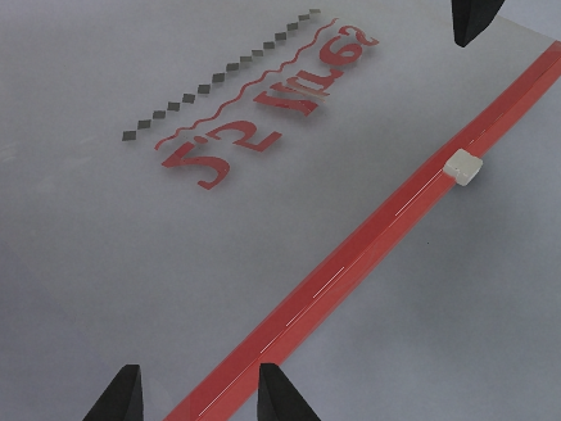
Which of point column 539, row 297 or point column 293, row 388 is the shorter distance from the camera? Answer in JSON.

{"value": "point column 293, row 388"}

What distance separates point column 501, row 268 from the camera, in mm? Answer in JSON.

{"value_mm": 212}

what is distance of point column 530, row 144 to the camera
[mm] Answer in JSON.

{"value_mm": 253}

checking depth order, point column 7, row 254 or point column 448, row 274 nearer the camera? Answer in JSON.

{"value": "point column 7, row 254"}

